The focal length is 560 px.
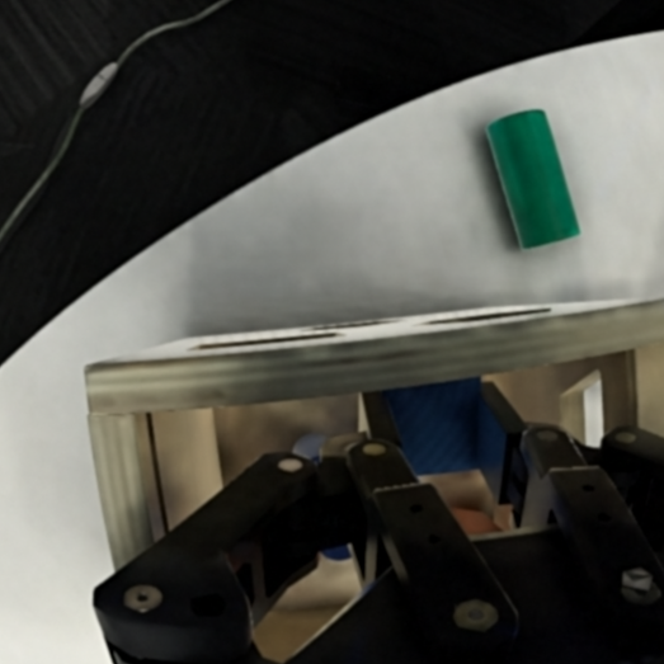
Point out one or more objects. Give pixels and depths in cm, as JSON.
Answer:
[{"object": "green cylinder", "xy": [533, 158], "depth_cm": 23.0}]

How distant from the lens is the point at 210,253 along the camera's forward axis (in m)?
0.243

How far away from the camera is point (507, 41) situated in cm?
97.6

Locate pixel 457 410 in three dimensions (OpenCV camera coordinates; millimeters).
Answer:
(36, 23, 157)

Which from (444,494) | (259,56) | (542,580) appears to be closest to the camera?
(542,580)

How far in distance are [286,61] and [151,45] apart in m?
0.257

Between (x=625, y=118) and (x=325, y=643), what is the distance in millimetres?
300

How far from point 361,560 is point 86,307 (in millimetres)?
179

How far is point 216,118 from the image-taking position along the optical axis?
0.917 meters

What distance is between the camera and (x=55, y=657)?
9.40 inches

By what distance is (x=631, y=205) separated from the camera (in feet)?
0.877

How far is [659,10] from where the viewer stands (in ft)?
1.446

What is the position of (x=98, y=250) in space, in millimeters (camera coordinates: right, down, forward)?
(-404, -133, 901)

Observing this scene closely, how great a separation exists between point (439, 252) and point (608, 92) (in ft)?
0.462

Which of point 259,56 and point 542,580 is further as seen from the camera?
point 259,56

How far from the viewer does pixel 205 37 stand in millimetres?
910

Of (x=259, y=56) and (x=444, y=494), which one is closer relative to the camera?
(x=444, y=494)

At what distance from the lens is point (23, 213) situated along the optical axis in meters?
0.882
